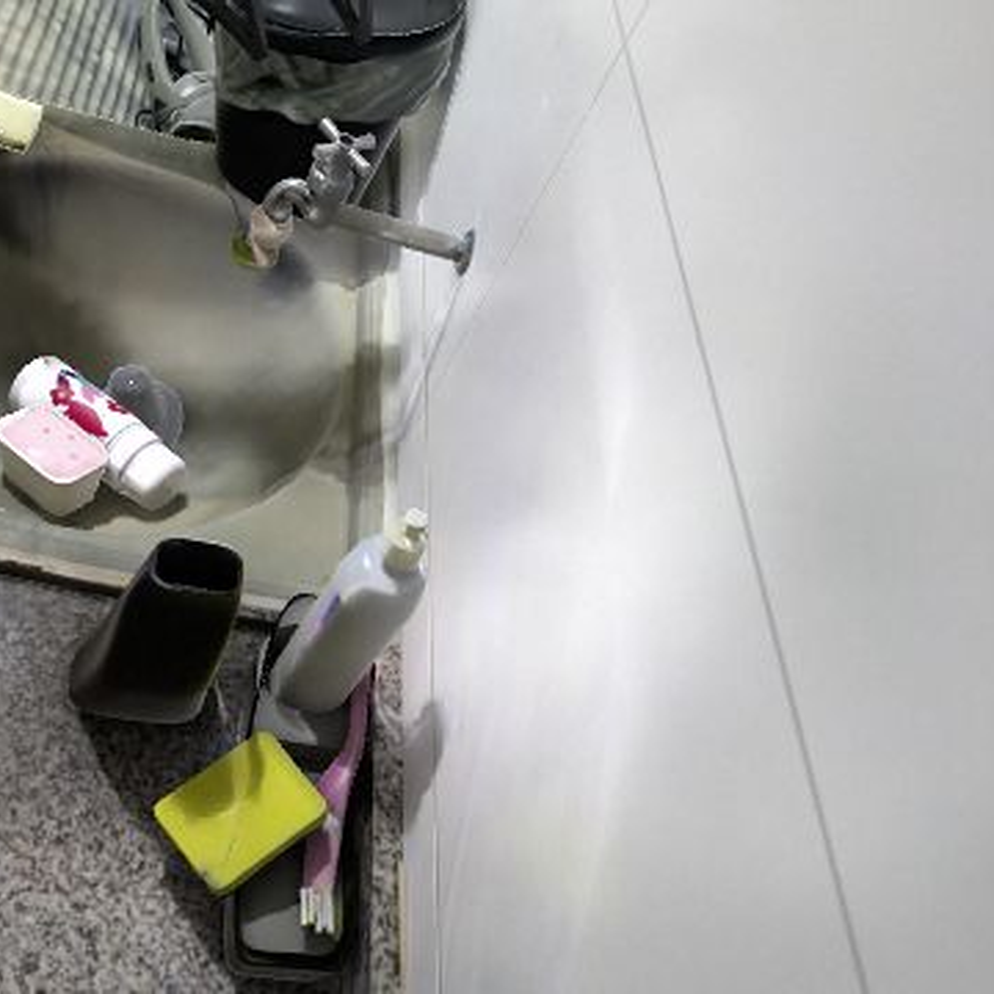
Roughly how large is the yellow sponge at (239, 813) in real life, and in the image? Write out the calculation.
Actual size ≈ 9.1 cm
Opposite edges: (182, 857), (297, 770)
Size in the image = √((297 - 182)² + (857 - 770)²) = 144 px
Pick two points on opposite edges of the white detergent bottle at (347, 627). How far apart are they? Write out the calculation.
Actual size ≈ 5.5 cm
Opposite edges: (313, 605), (383, 651)
Size in the image = √((383 - 313)² + (651 - 605)²) = 84 px
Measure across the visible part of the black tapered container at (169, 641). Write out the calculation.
Actual size ≈ 7.6 cm
Opposite edges: (110, 610), (223, 654)
Size in the image = √((223 - 110)² + (654 - 610)²) = 121 px
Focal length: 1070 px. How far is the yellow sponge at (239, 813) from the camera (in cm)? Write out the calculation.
Distance = focal length · actual size / size in the image = 1070 · 9.1 / 144 = 67.6 cm
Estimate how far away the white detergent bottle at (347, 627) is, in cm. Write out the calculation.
Distance = focal length · actual size / size in the image = 1070 · 5.5 / 84 = 70.1 cm
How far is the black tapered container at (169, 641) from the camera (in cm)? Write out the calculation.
Distance = focal length · actual size / size in the image = 1070 · 7.6 / 121 = 67.2 cm
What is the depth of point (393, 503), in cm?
92.1
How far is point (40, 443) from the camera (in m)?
1.020
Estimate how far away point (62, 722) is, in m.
0.762
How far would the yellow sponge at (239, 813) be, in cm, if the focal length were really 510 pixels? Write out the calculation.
Distance = focal length · actual size / size in the image = 510 · 9.1 / 144 = 32.2 cm
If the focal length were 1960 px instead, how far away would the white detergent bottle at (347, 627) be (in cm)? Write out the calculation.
Distance = focal length · actual size / size in the image = 1960 · 5.5 / 84 = 128.3 cm
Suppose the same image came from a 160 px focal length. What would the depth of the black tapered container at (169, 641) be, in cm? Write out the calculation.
Distance = focal length · actual size / size in the image = 160 · 7.6 / 121 = 10.0 cm
